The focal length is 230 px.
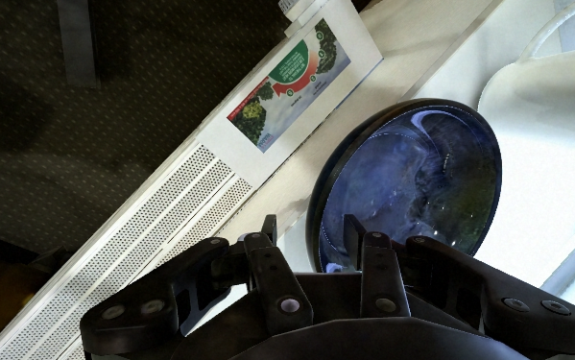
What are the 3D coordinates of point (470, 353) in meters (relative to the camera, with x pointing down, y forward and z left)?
(0.019, 0.025, -0.020)

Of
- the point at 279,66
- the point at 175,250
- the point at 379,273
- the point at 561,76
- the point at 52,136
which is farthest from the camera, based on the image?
the point at 52,136

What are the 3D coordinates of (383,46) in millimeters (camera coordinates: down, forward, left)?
(-244, 428, -177)

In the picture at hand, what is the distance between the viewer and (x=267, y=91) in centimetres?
34.3

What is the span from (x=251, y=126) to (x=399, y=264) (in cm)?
29.0

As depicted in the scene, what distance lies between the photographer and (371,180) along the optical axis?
0.748ft

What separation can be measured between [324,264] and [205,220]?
0.238 metres

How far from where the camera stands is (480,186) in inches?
8.45

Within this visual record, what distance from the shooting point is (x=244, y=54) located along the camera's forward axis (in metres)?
0.856

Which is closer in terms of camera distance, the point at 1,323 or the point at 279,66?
the point at 279,66

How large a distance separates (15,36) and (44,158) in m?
0.345

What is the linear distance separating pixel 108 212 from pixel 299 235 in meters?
0.914

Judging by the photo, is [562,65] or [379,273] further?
[562,65]

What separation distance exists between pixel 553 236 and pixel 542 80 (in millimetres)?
369

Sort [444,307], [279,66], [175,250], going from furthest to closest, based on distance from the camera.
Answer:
[175,250], [279,66], [444,307]

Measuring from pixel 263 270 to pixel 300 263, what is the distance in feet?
0.574

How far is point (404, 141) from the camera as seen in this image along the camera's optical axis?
21.9 cm

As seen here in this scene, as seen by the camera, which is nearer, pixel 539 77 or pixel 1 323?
pixel 539 77

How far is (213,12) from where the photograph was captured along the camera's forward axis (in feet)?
2.614

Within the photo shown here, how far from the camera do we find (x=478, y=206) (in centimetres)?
22.0

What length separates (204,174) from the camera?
0.351 meters

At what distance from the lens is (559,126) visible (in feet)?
0.610

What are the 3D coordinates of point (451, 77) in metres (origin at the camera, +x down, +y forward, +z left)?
(-0.104, 0.234, -0.167)
